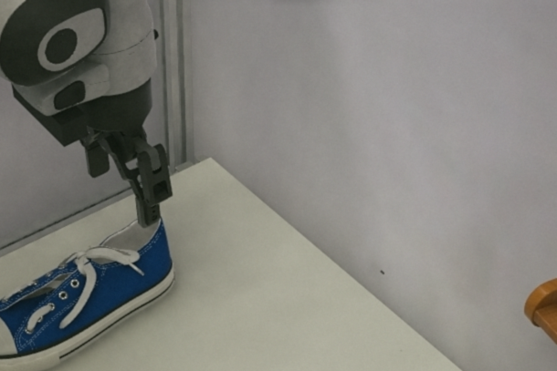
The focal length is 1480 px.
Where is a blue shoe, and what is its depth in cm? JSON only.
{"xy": [103, 276], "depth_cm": 150.6}
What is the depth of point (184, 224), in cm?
164.6
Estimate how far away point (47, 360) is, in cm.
147.8
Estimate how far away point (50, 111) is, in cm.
129.1
